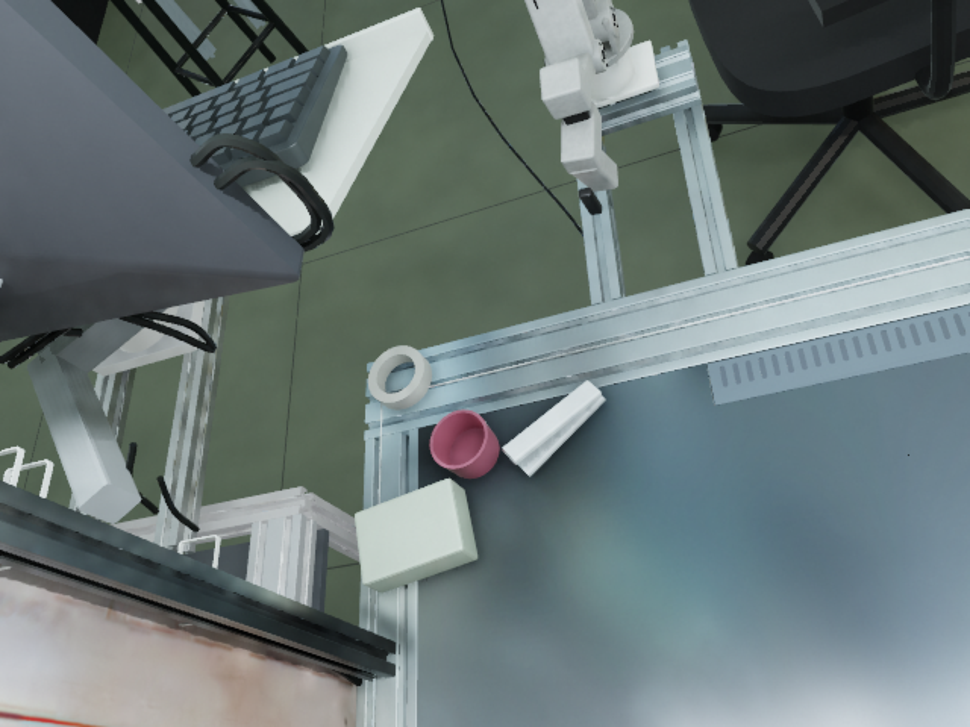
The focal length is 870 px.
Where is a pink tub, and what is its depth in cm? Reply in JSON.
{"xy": [467, 455], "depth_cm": 82.0}
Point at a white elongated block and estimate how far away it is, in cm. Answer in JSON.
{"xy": [541, 441], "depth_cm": 76.5}
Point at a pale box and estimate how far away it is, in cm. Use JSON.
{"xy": [388, 553], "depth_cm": 76.8}
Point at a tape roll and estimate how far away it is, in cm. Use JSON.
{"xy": [403, 353], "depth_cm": 88.7}
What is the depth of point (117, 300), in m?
0.40
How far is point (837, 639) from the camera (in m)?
0.63
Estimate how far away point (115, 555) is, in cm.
50.4
